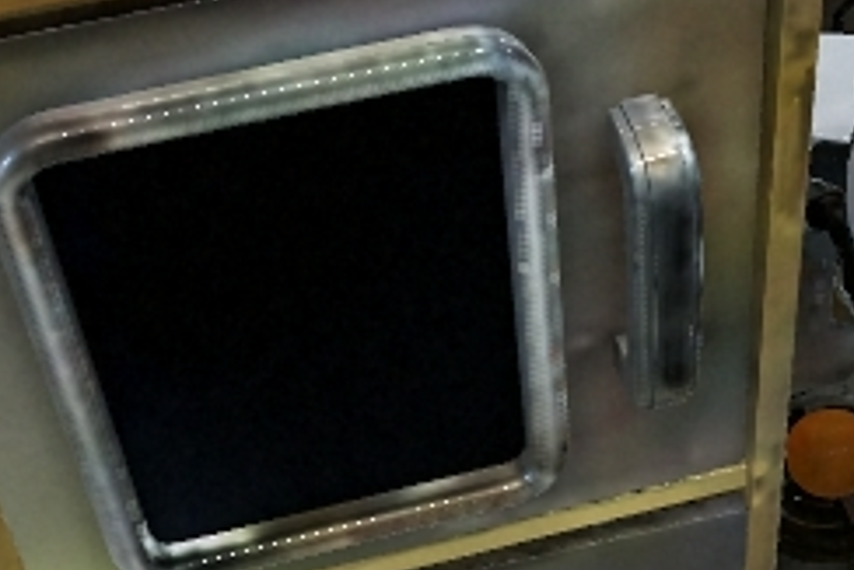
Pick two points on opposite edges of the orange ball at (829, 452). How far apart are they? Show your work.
True size ~ 4.0 cm
Opposite edges: (829, 410), (829, 495)
Size in pixels = 495 - 410 = 85 px
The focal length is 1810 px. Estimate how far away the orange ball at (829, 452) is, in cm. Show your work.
Distance from the camera = focal length * true size / size in pixels = 1810 * 4.0 / 85 = 85.2 cm
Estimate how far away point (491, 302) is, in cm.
55.7
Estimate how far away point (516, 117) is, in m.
0.494
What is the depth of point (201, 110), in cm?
46.4
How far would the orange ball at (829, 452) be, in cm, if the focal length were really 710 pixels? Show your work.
Distance from the camera = focal length * true size / size in pixels = 710 * 4.0 / 85 = 33.4 cm
